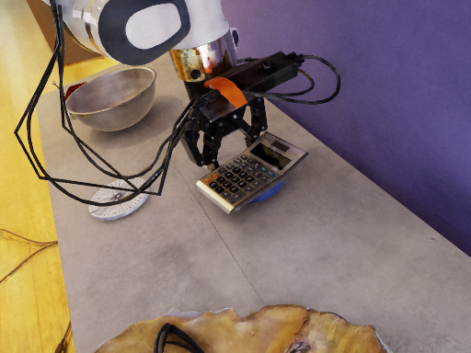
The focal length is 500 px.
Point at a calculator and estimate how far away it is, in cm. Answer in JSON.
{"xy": [242, 175], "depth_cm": 72.8}
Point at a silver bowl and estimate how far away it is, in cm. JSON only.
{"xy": [105, 113], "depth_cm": 97.0}
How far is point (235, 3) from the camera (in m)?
0.957
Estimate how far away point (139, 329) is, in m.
0.542
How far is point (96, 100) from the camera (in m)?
1.114
